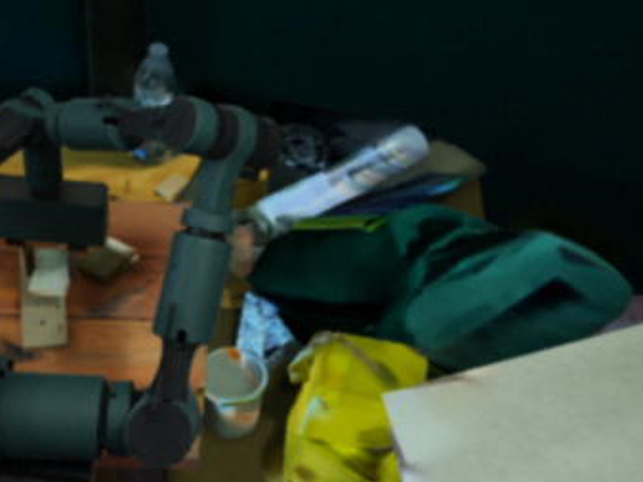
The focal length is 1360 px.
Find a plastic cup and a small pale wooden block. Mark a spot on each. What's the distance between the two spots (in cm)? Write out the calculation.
Plastic cup: at (226, 420), depth ≈ 184.5 cm
Small pale wooden block: at (54, 275), depth ≈ 181.5 cm
Offset across the image ≈ 30.3 cm
Depth offset = 184.5 − 181.5 = 3.0 cm
Total distance = √(offset across the image² + depth offset²) = √(30.3² + 3.0²) = 30.4 cm
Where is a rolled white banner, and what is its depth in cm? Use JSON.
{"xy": [384, 159], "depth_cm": 215.3}
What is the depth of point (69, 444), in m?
1.48
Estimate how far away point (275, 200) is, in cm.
205.2
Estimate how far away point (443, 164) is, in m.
2.24
